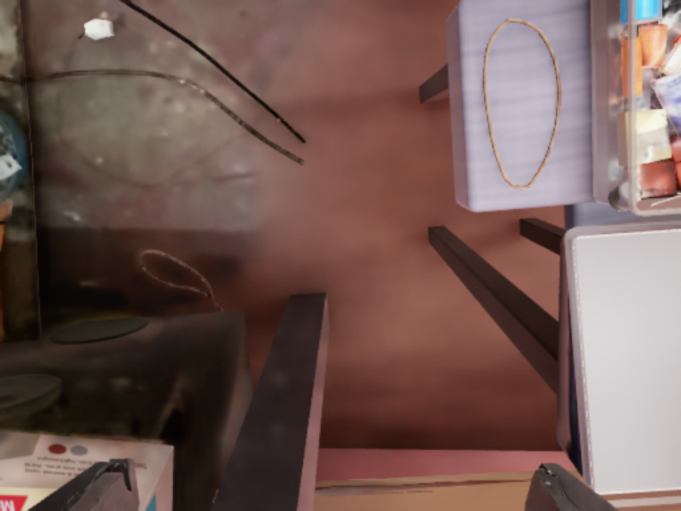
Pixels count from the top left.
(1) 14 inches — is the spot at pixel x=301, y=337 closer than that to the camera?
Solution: Nope.
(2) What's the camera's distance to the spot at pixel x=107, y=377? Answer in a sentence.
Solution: Seen from the camera, the spot at pixel x=107, y=377 lies at a depth of 28.6 inches.
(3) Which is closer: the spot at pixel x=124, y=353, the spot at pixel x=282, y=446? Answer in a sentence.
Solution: Out of the spot at pixel x=124, y=353 and the spot at pixel x=282, y=446, closest to the camera is the spot at pixel x=282, y=446.
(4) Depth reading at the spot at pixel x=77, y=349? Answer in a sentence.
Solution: Along the camera's viewing axis, the spot at pixel x=77, y=349 is 33.4 inches out.
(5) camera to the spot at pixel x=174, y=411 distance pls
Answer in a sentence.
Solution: The camera depth at the spot at pixel x=174, y=411 is 24.0 inches.
